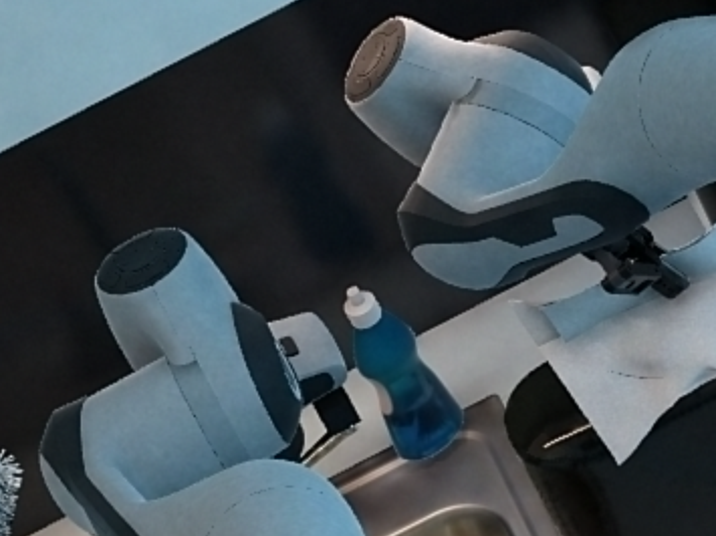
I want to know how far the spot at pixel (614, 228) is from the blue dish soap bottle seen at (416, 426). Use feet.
2.4 feet
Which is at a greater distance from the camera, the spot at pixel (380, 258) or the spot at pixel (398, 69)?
The spot at pixel (380, 258)
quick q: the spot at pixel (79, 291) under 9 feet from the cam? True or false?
False
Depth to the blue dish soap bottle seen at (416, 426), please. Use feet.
13.4 feet
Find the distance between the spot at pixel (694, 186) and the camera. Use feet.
11.0 feet
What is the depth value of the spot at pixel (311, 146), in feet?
13.3 feet
